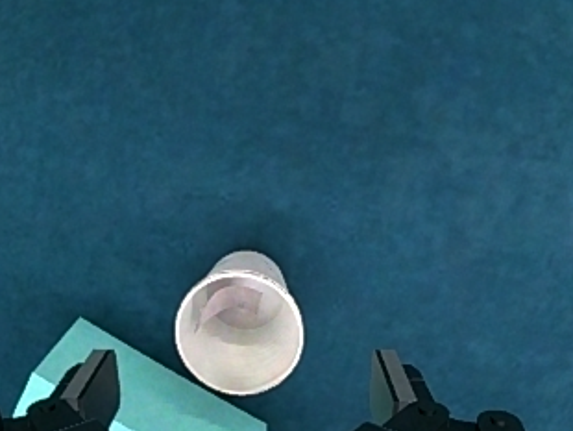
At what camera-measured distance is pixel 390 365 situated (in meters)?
0.17

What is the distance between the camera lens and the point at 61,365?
33.3 cm

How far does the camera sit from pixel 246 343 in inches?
14.79

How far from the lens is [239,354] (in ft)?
1.18

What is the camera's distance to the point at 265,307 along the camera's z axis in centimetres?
39.2

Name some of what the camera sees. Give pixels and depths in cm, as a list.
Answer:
- curved thin strip (233,300): 38.6 cm
- white cylindrical container (237,361): 35.2 cm

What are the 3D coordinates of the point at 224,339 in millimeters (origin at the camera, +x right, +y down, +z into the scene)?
(-41, 80, 373)

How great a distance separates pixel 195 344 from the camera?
33.7 cm

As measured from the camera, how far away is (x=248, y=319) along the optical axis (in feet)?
1.29

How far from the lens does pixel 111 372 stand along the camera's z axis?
0.585ft
